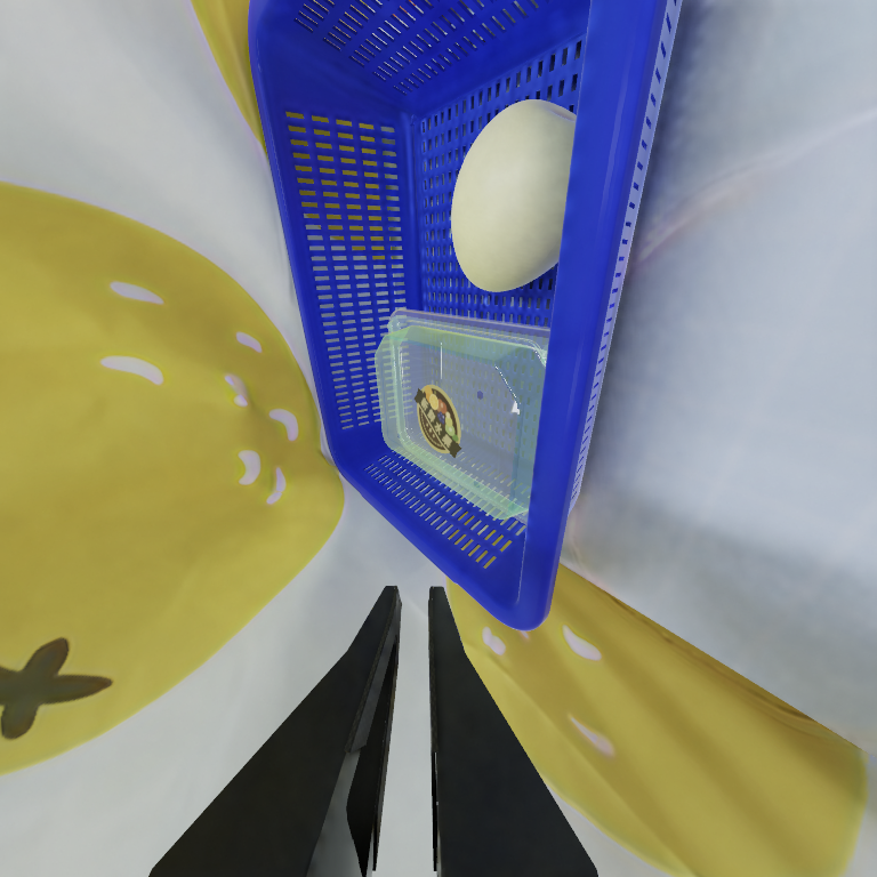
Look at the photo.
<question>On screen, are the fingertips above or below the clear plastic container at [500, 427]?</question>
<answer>below</answer>
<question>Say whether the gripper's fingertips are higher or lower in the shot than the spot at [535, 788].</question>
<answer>higher</answer>
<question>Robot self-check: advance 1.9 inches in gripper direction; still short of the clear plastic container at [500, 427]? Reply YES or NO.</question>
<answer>YES</answer>
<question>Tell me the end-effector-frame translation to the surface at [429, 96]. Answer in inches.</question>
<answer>0.1 inches to the right, 9.0 inches up, 9.3 inches forward</answer>
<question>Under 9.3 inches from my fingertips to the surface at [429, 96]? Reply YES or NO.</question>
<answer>NO</answer>
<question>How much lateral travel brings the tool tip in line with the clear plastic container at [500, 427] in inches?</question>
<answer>1.7 inches to the right</answer>
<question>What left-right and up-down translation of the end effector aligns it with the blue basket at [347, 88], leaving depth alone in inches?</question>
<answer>2.2 inches to the left, 9.2 inches up</answer>
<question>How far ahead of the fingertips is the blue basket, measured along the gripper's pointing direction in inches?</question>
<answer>~9.3 inches</answer>
